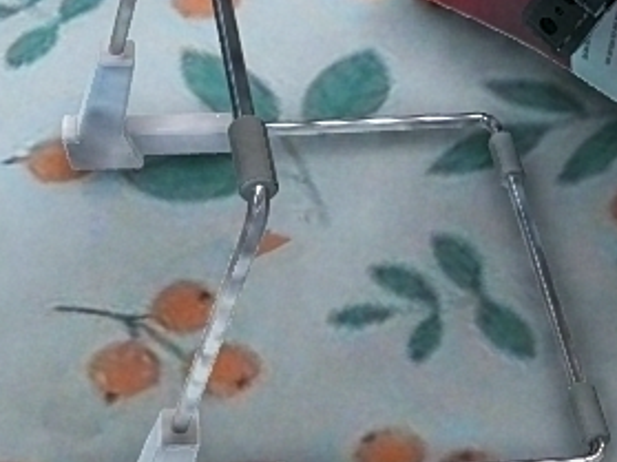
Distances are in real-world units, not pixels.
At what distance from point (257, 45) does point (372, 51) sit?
42 mm

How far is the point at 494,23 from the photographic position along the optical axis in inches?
21.97

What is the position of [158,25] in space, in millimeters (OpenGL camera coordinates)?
(-55, 74, -567)

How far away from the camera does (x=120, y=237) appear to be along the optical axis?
495mm

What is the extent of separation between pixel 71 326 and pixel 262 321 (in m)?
0.058

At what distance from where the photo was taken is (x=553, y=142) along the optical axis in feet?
1.741

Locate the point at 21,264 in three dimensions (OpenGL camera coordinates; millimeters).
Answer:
(-90, -11, -486)

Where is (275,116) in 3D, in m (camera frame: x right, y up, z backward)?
(-0.011, 0.040, -0.536)

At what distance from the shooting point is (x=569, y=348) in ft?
1.506

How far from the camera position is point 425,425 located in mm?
446

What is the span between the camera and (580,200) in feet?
1.680

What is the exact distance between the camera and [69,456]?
436 mm

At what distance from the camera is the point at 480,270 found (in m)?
0.489

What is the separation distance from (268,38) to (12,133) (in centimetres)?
10.1

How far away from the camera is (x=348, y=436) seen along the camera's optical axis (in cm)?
44.3

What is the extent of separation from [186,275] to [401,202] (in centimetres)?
7.7
